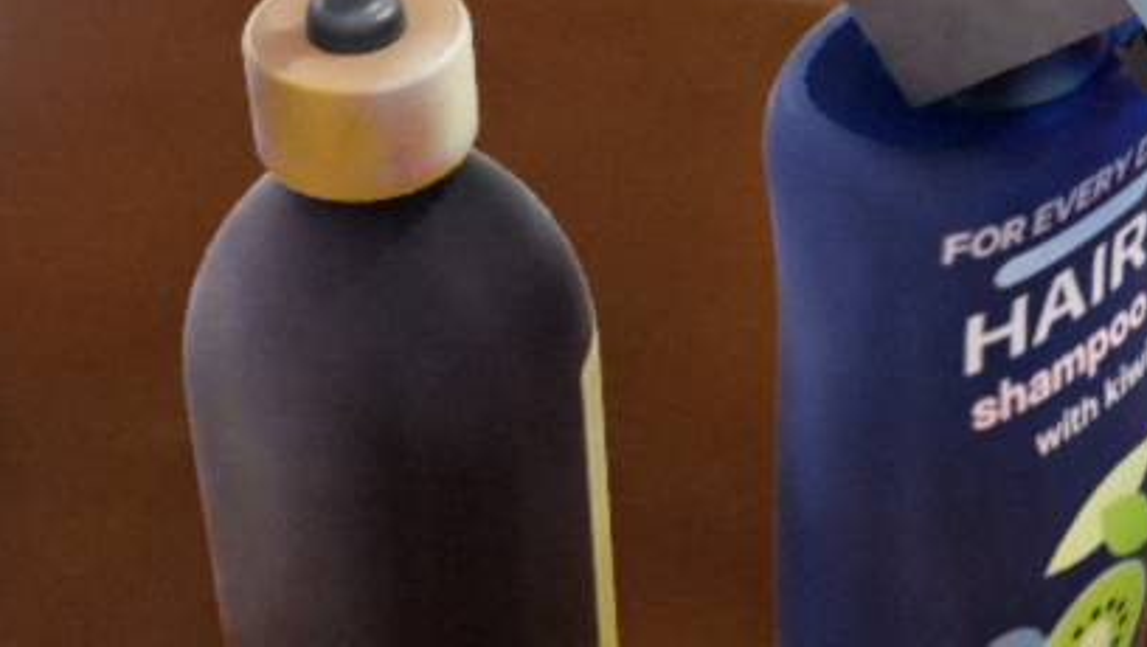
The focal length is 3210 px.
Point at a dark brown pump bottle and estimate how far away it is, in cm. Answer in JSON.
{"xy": [459, 386], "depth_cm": 55.1}
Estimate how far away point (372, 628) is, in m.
0.572
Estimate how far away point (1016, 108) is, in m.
0.491
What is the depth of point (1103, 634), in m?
0.562
